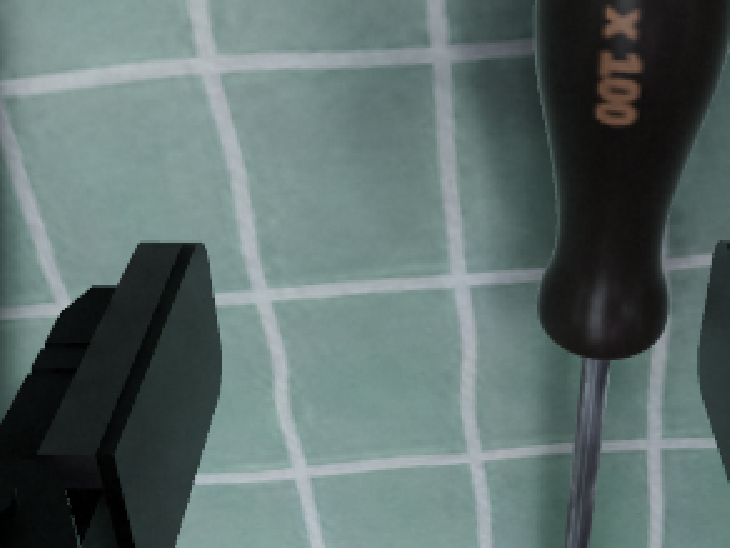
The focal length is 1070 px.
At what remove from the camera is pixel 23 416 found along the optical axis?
0.10m

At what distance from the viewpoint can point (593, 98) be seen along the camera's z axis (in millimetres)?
156

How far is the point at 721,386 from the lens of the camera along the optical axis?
119 mm

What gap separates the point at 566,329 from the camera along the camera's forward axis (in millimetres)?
187

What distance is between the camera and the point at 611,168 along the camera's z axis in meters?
0.16

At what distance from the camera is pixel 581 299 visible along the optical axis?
0.18m

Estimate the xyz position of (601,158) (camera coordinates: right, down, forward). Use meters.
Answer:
(0.037, -0.018, 0.163)

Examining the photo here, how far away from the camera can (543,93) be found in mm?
165

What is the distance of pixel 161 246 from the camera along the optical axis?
12.1 centimetres

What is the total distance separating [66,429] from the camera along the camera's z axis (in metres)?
0.10
